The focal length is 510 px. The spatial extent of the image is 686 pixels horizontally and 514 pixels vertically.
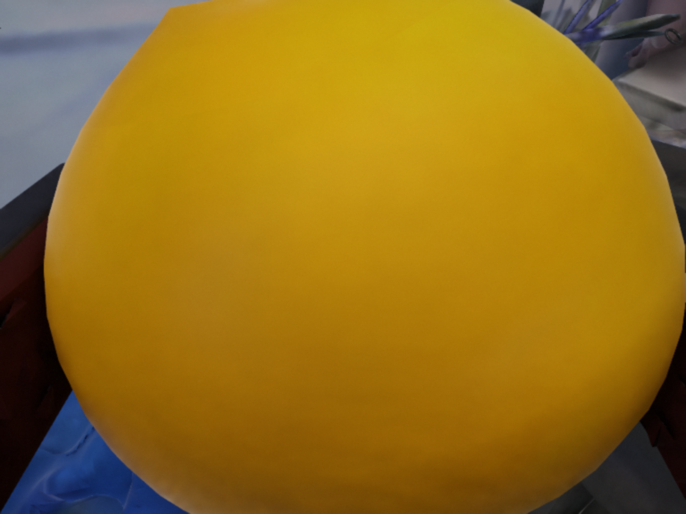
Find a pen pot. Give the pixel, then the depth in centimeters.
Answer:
(617, 31), 55.5 centimeters

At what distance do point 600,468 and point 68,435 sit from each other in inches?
12.33

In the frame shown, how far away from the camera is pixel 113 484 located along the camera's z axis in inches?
11.08

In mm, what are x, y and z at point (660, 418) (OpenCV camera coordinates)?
(30, 15, 48)

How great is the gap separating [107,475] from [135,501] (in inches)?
1.24

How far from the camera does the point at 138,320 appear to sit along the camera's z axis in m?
0.035

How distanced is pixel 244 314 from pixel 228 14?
2.9 cm

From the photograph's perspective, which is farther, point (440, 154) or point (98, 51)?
point (98, 51)

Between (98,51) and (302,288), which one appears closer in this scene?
(302,288)

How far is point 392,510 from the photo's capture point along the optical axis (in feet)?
0.114

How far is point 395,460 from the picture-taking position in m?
0.032

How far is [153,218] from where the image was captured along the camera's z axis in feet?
0.116

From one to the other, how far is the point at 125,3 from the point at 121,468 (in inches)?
10.78

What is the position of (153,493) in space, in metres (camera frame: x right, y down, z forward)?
(-0.097, 0.120, 0.260)

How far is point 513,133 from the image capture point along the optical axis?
0.035 meters

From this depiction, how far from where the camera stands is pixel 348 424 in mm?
32

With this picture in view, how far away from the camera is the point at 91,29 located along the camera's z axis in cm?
30.7

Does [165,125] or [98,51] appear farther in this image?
[98,51]
